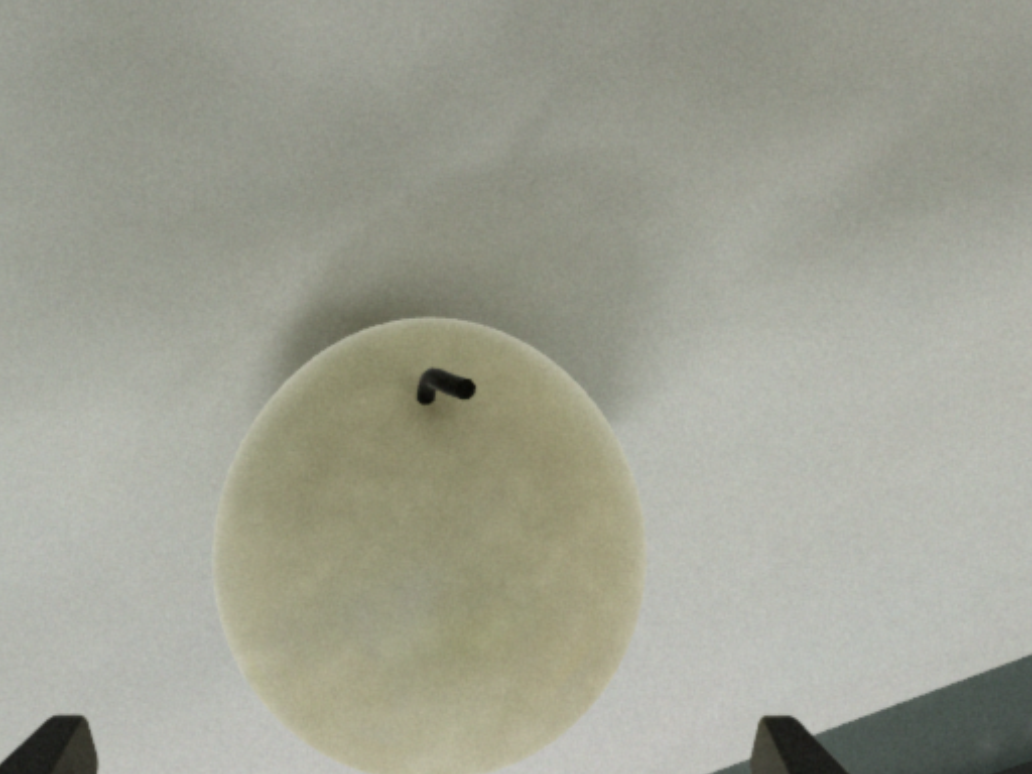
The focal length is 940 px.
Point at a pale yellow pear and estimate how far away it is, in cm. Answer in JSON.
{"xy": [440, 581], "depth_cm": 12.4}
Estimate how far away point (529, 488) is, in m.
0.126
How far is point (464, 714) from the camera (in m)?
0.134
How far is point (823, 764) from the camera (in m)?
0.109
